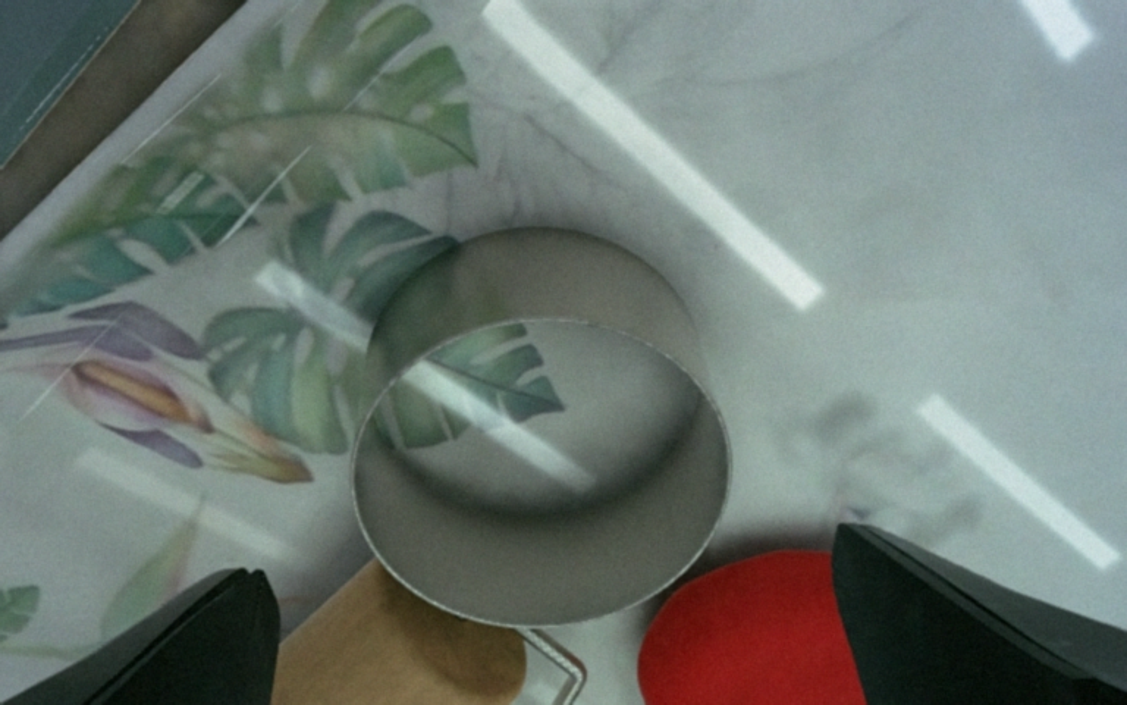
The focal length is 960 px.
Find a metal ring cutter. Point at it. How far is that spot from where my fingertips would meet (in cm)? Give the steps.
Where the fingertips would meet: pixel (555, 542), depth ≈ 14.1 cm
Metal ring cutter: pixel (479, 276), depth ≈ 16.6 cm
Ahead = object depth - fingertip depth = 16.6 - 14.1 = 2.5 cm
Right of the fingertips ≈ -1.4 cm
Down from the fingertips ≈ -4.1 cm
Total distance = √(ahead² + right² + down²) = √(2.5² + (-1.4)² + (-4.1)²) = 5.0 cm
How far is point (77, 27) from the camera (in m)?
0.146
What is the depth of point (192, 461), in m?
0.202
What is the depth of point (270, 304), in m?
0.185
